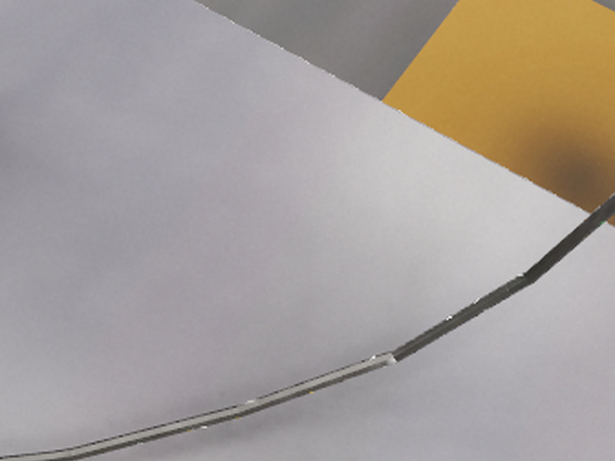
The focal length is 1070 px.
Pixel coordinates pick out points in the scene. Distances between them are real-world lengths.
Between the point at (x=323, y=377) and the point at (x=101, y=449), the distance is 0.07 metres.
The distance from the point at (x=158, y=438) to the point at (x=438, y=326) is 0.09 metres.
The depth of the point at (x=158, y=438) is 0.32 metres.
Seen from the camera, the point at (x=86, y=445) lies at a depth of 0.32 metres.
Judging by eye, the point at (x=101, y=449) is 0.32 metres from the camera.
